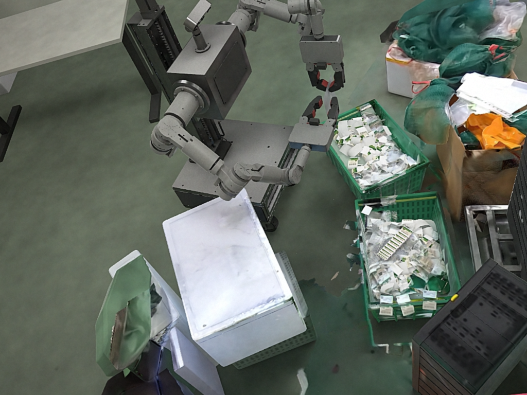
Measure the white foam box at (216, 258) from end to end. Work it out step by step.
Real size ≈ 64.8 cm
Opposite edges: (194, 207), (257, 351)
Size in pixels = √((257 - 194)² + (351 - 207)²) = 157 px
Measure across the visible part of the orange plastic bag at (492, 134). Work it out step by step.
Real size ≈ 13.9 cm
Opposite edges: (482, 147), (504, 121)
Size in pixels = √((504 - 482)² + (147 - 121)²) = 34 px
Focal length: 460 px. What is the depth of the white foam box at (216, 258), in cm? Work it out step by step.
Distance = focal length × real size / size in pixels = 460 × 64.8 / 157 = 189.9 cm
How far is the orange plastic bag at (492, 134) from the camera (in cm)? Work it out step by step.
Distance = focal length × real size / size in pixels = 460 × 13.9 / 34 = 188.1 cm
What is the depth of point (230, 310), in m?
1.659
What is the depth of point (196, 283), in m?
1.763
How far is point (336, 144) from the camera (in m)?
2.607
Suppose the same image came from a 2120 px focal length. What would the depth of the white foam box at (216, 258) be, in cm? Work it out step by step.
Distance = focal length × real size / size in pixels = 2120 × 64.8 / 157 = 875.0 cm
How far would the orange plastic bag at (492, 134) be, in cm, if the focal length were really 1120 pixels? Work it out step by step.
Distance = focal length × real size / size in pixels = 1120 × 13.9 / 34 = 457.9 cm
